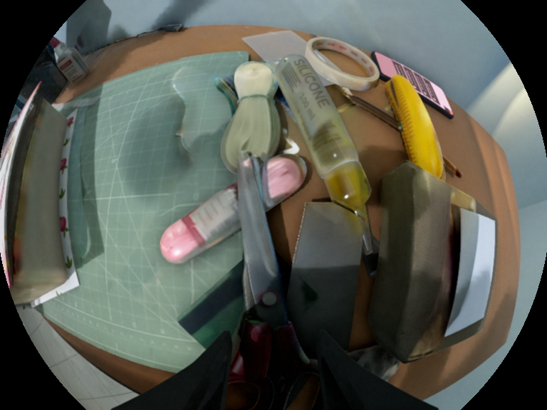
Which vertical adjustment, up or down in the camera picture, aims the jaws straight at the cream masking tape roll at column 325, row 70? Up
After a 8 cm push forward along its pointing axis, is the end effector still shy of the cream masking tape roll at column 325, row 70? Yes
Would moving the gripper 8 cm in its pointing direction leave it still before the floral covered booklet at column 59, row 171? No
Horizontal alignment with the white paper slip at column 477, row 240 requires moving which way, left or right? Right
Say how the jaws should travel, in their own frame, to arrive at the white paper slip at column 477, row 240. 15.2 cm to the right; 4.7 cm up; 0.5 cm forward
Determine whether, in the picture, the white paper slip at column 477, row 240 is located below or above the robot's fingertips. Above
